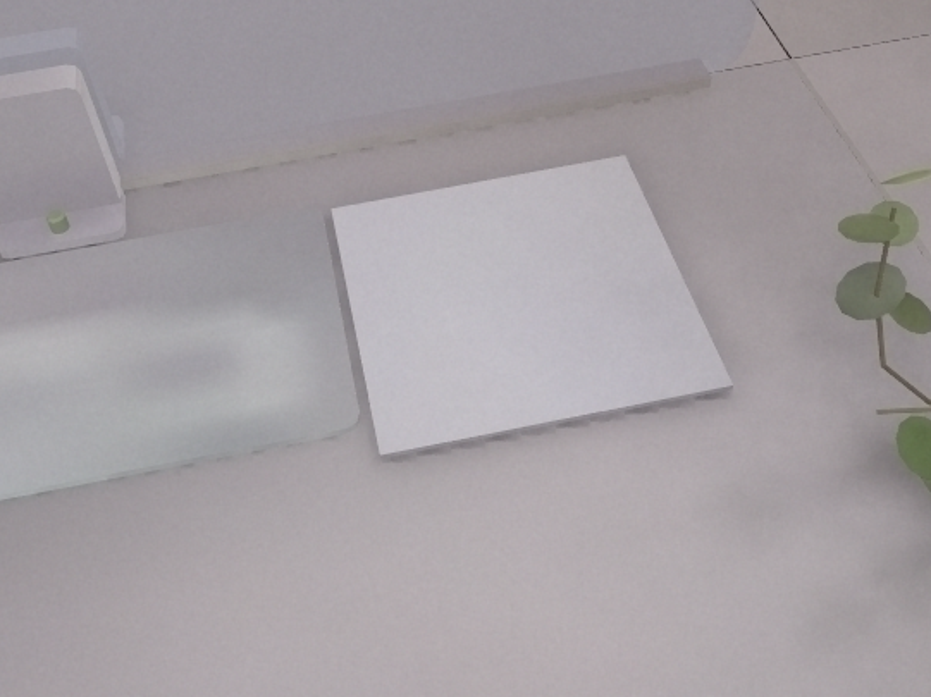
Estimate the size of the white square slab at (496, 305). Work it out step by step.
True span ~ 8.7 cm
Edge pixels: (356, 333), (677, 270)
Apparent span = sqrt((677 - 356)**2 + (333 - 270)**2) = 327 px
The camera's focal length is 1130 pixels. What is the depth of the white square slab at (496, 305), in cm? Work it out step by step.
Distance = focal length * true span / apparent span = 1130 * 8.7 / 327 = 30.1 cm
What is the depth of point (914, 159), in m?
0.33
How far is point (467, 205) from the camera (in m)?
0.32
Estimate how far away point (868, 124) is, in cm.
33.9
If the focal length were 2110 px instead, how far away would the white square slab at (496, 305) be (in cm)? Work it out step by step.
Distance = focal length * true span / apparent span = 2110 * 8.7 / 327 = 56.1 cm
